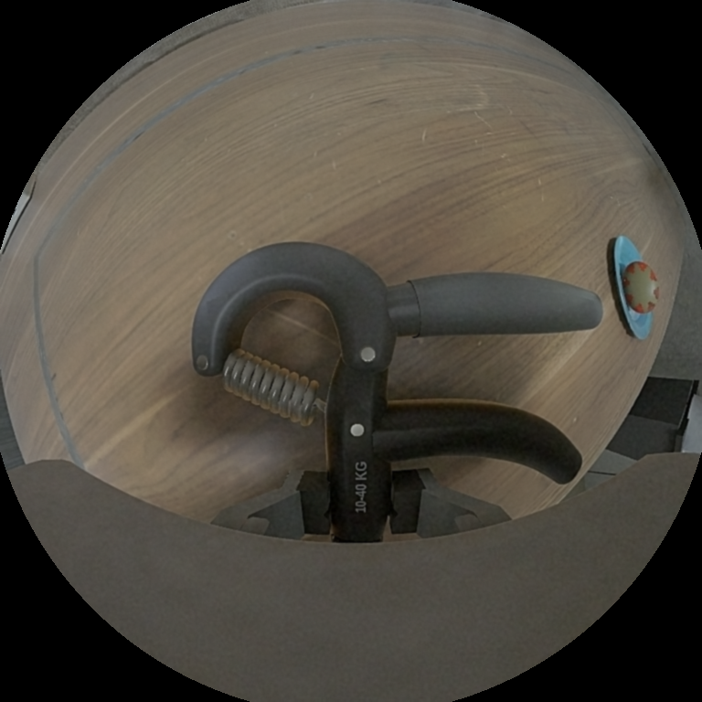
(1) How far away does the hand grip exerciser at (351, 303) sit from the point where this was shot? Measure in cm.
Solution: About 7 centimetres.
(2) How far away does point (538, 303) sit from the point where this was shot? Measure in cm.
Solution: About 6 centimetres.
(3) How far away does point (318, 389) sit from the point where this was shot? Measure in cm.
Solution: About 12 centimetres.
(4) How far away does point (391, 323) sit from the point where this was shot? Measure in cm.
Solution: About 7 centimetres.
